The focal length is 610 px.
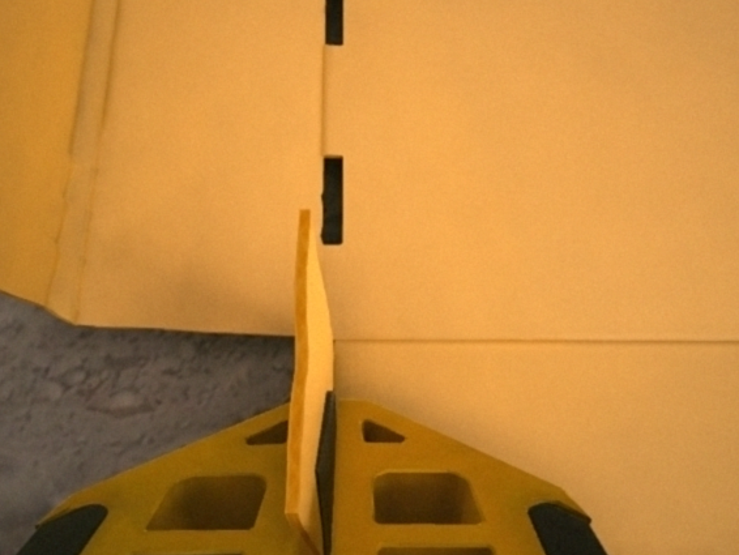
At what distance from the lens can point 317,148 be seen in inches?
4.80

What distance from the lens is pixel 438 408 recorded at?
10.6 cm

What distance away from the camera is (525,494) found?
0.065 metres

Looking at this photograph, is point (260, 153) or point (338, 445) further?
point (260, 153)

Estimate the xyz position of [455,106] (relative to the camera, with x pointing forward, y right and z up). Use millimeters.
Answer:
(127, 18, 36)

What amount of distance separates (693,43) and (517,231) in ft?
0.210

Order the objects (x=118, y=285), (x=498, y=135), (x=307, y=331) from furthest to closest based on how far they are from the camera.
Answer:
(x=498, y=135) > (x=118, y=285) > (x=307, y=331)

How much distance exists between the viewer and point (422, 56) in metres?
0.130

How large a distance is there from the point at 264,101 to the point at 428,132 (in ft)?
0.110

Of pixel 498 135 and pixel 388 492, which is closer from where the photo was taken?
pixel 388 492

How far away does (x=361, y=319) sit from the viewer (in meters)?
0.113

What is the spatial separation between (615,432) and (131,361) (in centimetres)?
9.7

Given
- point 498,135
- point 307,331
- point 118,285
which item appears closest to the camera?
point 307,331

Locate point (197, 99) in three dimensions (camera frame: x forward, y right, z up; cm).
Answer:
(11.8, -3.3, 3.4)

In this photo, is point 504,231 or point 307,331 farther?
point 504,231

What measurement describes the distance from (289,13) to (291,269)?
0.057 metres

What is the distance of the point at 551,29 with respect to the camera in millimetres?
135

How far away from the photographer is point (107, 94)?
0.113m

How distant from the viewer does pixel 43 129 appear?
3.89 inches

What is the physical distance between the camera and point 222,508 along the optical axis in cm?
7.3

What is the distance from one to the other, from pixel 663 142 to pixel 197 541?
0.118 meters

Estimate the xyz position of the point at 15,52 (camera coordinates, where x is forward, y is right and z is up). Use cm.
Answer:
(9.3, -5.4, 3.4)

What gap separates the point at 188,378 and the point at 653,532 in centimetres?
9.2
